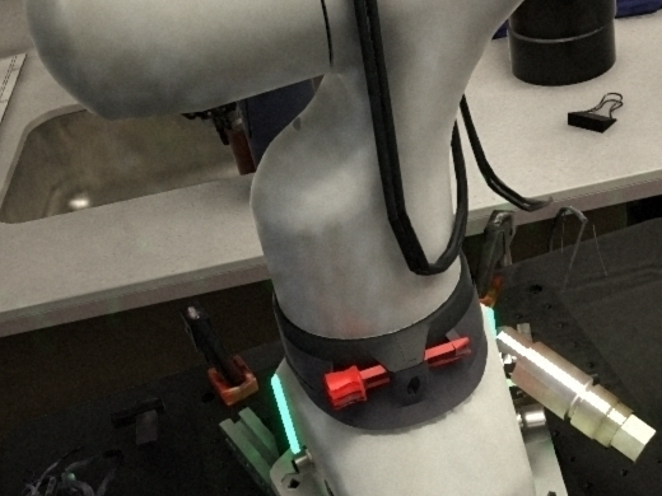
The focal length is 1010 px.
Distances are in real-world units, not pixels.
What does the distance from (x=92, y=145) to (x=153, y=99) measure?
34.44 inches

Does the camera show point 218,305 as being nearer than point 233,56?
No

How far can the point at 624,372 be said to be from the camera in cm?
74.1

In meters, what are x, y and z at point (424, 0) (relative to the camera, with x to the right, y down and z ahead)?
(0.043, -0.113, 0.459)

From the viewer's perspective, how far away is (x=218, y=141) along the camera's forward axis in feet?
4.322

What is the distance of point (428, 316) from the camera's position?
1.835 feet

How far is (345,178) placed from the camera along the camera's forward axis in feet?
1.671

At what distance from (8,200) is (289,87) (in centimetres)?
41.6

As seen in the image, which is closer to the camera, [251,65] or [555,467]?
[251,65]

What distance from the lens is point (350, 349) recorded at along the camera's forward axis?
55.5 centimetres

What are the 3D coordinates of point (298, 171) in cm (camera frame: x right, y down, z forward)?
(-1.7, -4.0, 52.6)

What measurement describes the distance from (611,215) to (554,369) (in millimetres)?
367

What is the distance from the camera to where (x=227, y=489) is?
71.8 cm

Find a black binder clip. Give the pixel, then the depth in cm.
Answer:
[576,117], 96.8 cm

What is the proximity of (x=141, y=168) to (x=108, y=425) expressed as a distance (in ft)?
1.887

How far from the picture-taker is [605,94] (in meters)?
0.994

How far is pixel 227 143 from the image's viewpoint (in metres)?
1.165

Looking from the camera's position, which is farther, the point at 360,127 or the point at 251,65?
the point at 360,127
